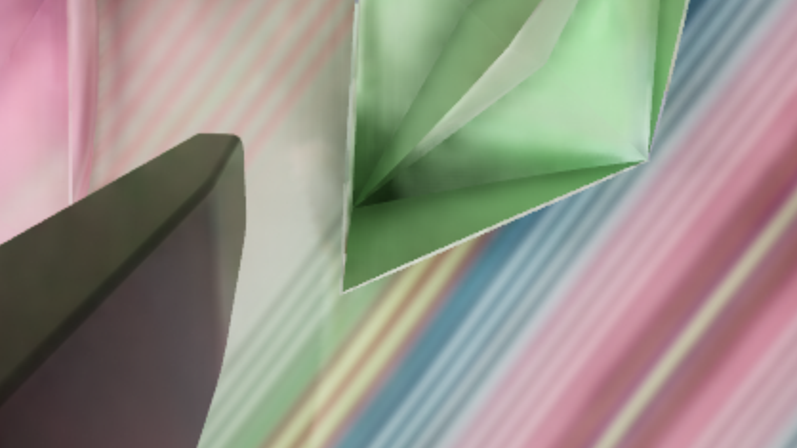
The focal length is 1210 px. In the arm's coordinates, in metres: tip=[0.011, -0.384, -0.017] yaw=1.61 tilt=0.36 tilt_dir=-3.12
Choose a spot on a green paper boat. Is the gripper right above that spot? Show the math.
Green paper boat: at (460, 4)
Spot straight below the gripper: (499, 143)
Offset right in the picture ≈ -0.005 m
Offset up in the picture ≈ 0.017 m
Picture right, in the arm's axes = (cos(yaw), sin(yaw)) = (cos(1.61), sin(1.61)) = (-0.039, 0.999)
Picture up, in the arm's axes = (-sin(yaw), cos(yaw)) = (-0.999, -0.039)
Move = offset right × picture right + offset up × picture up = -0.005 × (-0.039, 0.999) + 0.017 × (-0.999, -0.039) = (-0.017, -0.006) m
Goal = tip + move = (0.011, -0.384) + (-0.017, -0.006) = (-0.006, -0.390) m
Length of the move = √((-0.017)² + (-0.006)²) = 0.018 m
Lined up (within 0.02 m)? 0.018 < 0.02, so yes
